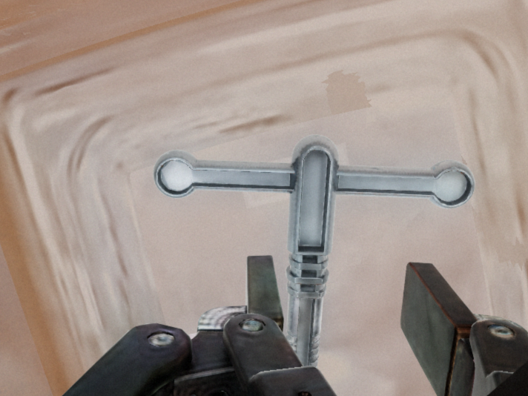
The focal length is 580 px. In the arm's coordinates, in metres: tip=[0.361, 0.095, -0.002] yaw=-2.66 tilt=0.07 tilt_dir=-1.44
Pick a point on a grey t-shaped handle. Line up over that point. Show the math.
Grey t-shaped handle: at (314, 183)
Going straight down, the gripper lands at: (307, 237)
Offset right in the picture ≈ 0.001 m
Offset up in the picture ≈ 0.021 m
Picture right, in the arm's axes = (cos(yaw), sin(yaw)) = (cos(-2.66), sin(-2.66)) = (-0.886, -0.463)
Picture up, in the arm's axes = (-sin(yaw), cos(yaw)) = (0.463, -0.886)
Move = offset right · picture right + offset up · picture up = 0.001 · (-0.886, -0.463) + 0.021 · (0.463, -0.886) = (0.009, -0.019) m
Target = tip + move = (0.361, 0.095) + (0.009, -0.019) = (0.370, 0.076) m
Length of the move = √(0.009² + (-0.019)²) = 0.021 m
Lined up already (within 0.02 m)? 0.021 ≥ 0.02, so no
